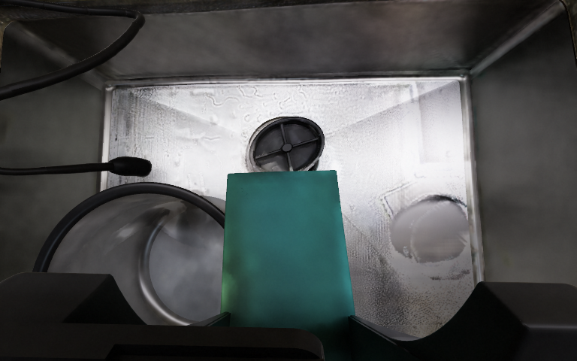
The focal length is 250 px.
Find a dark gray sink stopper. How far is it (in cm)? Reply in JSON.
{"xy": [279, 141], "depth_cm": 34.9}
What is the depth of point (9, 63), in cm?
24.8
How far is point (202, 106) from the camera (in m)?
0.369
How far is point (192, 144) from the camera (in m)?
0.366
